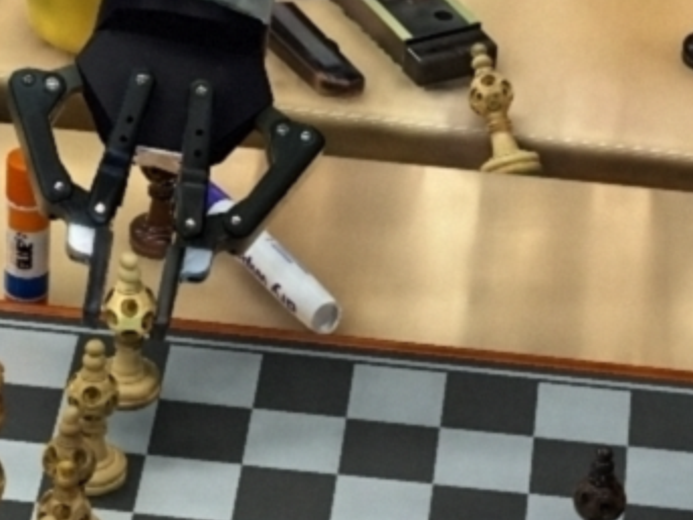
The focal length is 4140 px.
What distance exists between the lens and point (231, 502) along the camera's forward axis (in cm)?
168.0

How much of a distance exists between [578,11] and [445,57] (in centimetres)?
10.4

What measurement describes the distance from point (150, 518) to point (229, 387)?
0.097 meters

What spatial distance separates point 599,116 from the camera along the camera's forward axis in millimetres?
1982

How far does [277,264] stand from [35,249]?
0.112m

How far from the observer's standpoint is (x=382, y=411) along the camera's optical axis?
173.9cm

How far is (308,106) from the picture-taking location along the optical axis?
1.973 metres

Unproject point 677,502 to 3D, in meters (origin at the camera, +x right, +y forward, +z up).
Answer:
(0.136, 1.698, -0.100)

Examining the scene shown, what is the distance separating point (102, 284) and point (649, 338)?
278mm

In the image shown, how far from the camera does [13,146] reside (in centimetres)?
193.0

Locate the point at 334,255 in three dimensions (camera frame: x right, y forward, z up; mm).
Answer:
(-5, 1870, 2)

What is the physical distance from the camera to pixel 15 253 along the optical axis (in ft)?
5.878

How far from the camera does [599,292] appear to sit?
1.859 metres

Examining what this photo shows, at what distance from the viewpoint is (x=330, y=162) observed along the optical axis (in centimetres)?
193.5

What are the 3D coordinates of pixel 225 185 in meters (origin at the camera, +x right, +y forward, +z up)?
(-0.056, 1.913, 0.035)

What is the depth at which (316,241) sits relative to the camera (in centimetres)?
187.9

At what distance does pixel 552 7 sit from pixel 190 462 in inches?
17.77
